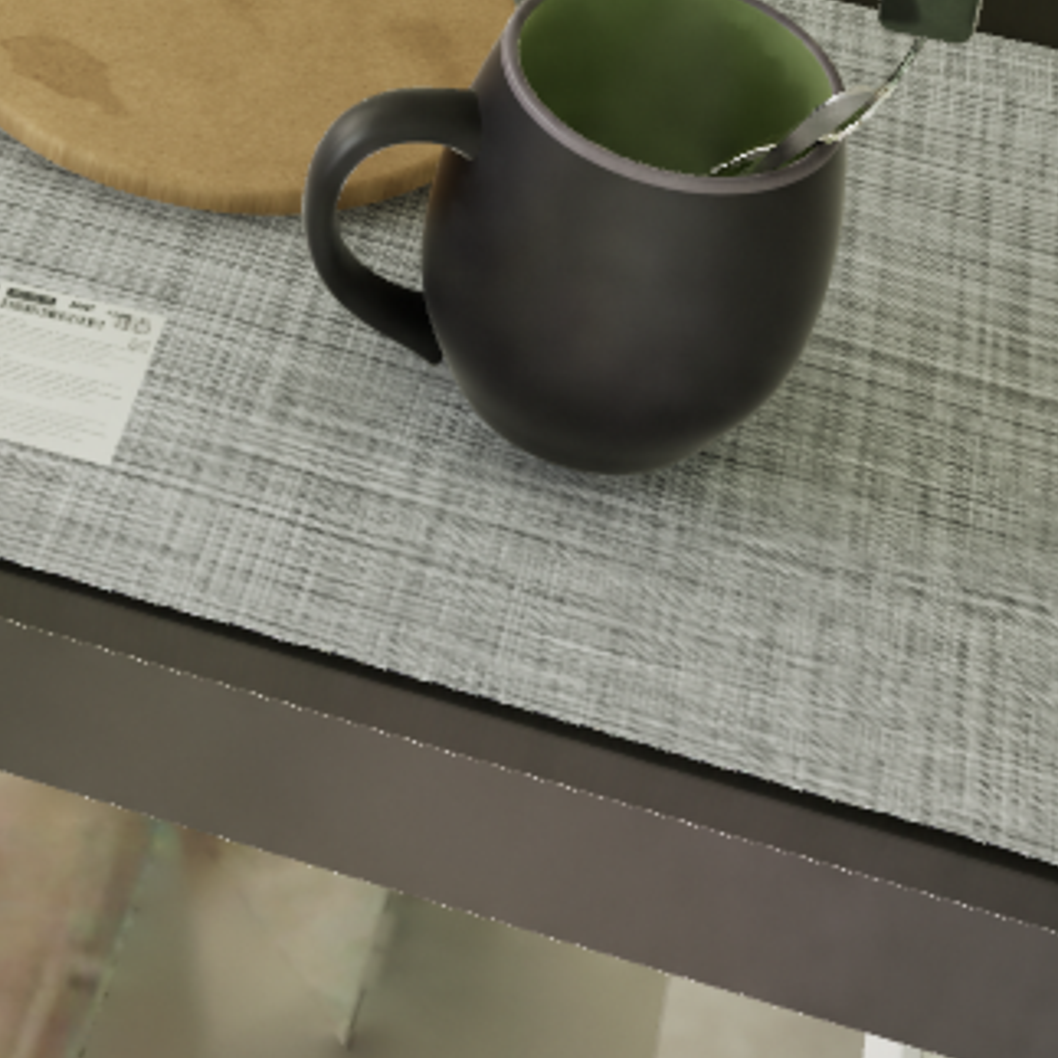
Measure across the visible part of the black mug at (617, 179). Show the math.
True span ≈ 12.6 cm
Edges: (455, 379), (763, 0)
Span in pixels = √((763 - 455)² + (379 - 0)²) = 488 px
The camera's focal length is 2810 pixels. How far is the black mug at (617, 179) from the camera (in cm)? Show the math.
Depth = focal length × true span / span in pixels = 2810 × 12.6 / 488 = 72.6 cm
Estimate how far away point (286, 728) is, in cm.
71.6
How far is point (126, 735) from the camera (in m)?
0.732
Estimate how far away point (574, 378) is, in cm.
69.5
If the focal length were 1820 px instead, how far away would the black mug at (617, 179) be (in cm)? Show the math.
Depth = focal length × true span / span in pixels = 1820 × 12.6 / 488 = 47.0 cm
